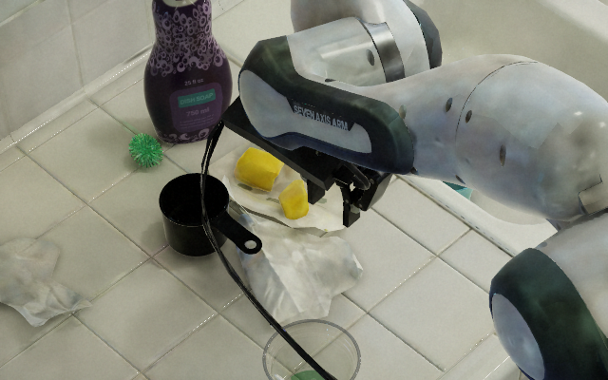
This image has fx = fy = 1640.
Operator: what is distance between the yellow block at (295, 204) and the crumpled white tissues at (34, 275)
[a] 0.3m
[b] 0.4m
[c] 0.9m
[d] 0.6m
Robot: a
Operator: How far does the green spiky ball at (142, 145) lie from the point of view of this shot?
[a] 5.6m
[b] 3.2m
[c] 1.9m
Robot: c
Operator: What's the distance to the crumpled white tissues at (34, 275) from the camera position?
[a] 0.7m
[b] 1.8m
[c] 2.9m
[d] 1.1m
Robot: b
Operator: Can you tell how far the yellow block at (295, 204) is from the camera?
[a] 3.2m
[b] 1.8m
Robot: b
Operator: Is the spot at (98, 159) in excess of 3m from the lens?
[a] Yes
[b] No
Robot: b
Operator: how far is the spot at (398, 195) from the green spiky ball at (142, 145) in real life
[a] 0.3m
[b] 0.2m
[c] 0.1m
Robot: a
